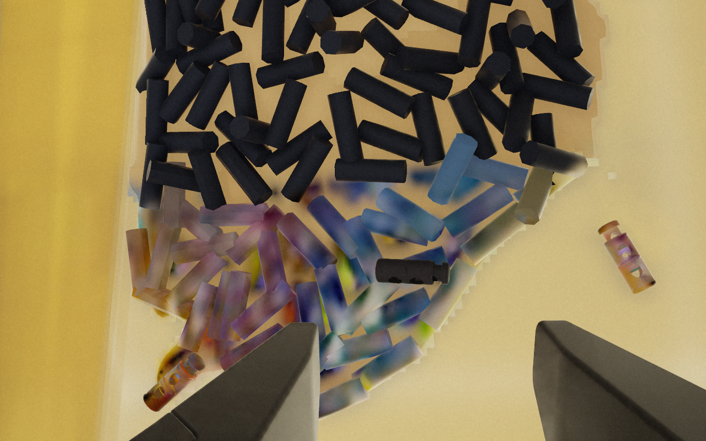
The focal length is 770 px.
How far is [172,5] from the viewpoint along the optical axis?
0.275m

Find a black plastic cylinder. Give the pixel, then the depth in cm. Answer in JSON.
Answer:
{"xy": [394, 267], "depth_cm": 24.8}

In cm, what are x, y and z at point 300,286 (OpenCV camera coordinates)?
(-1.8, 2.2, 26.1)

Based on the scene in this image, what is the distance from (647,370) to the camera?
8.7 centimetres

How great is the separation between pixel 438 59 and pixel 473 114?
22 millimetres

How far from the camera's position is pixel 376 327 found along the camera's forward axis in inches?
9.97

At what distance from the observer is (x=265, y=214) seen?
267 millimetres

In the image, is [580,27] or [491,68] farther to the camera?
[580,27]

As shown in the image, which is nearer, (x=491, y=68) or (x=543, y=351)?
(x=543, y=351)

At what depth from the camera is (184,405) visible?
0.258 ft

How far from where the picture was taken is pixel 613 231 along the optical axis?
0.243m

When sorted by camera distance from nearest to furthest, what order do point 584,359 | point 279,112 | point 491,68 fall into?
point 584,359 → point 491,68 → point 279,112

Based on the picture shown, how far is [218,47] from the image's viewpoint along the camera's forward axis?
0.872 ft

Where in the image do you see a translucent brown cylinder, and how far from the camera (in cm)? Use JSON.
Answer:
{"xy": [169, 391], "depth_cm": 26.4}

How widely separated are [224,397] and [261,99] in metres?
0.199

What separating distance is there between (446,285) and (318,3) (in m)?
0.101

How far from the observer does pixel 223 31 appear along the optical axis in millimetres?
274

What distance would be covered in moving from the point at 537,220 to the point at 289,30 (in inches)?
4.19

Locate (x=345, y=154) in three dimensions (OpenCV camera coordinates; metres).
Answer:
(-0.003, -0.022, 0.260)
